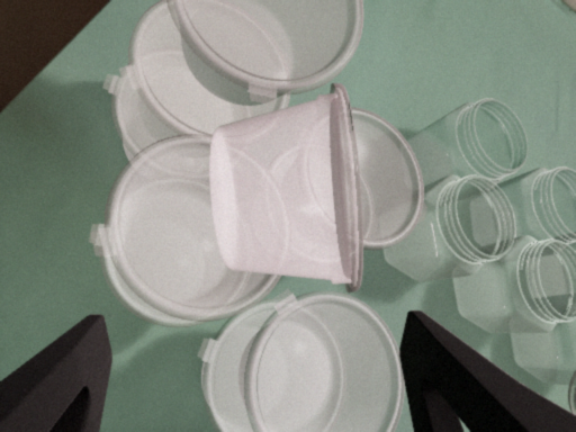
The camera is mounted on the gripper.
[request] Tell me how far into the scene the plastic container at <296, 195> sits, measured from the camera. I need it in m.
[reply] 0.139 metres
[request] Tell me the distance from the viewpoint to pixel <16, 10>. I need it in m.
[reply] 0.816 metres
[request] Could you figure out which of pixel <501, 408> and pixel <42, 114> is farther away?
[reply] pixel <42, 114>
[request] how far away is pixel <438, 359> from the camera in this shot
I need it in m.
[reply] 0.090 metres
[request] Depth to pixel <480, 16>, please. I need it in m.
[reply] 0.452 metres
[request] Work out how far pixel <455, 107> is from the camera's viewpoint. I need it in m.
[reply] 0.402 metres
